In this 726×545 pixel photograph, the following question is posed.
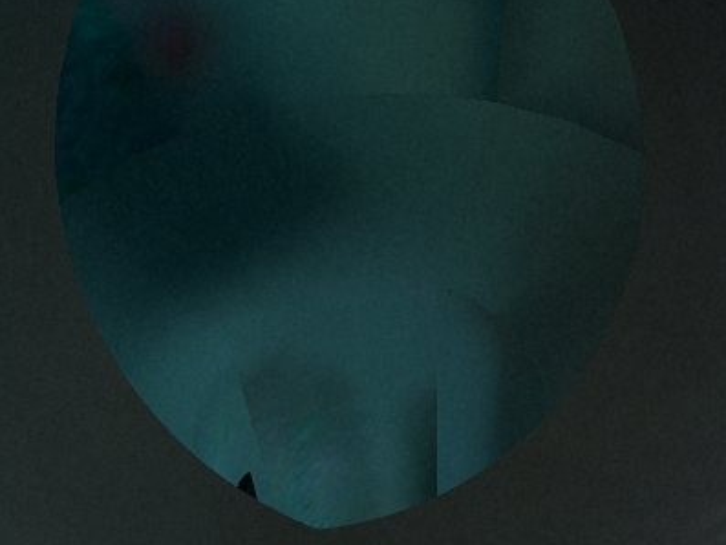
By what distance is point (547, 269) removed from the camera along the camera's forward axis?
7.8 centimetres

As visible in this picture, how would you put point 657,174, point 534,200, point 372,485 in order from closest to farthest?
point 657,174 → point 534,200 → point 372,485

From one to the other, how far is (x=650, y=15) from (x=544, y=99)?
68 mm

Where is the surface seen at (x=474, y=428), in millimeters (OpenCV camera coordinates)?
(15, 21, 97)

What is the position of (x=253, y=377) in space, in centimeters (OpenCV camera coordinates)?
(-1.3, 1.3, 8.7)

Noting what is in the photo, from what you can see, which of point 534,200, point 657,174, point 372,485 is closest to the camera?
point 657,174

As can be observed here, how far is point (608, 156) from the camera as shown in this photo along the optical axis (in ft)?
0.25

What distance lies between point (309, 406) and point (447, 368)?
0.067 feet

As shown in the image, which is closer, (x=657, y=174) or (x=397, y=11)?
(x=657, y=174)

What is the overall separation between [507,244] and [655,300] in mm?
65

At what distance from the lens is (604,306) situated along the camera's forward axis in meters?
0.07

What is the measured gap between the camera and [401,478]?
11.6 cm

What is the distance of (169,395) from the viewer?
0.07 meters

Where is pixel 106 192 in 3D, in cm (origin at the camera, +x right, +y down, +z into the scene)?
(-2.9, -0.9, 7.9)

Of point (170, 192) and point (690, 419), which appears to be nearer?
point (690, 419)

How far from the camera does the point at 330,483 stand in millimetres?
114

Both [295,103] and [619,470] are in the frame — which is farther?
[295,103]

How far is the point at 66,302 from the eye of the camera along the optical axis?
17 mm

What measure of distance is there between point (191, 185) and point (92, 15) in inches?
0.84

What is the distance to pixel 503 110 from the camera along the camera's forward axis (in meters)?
0.08

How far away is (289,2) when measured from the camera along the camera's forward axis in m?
0.08
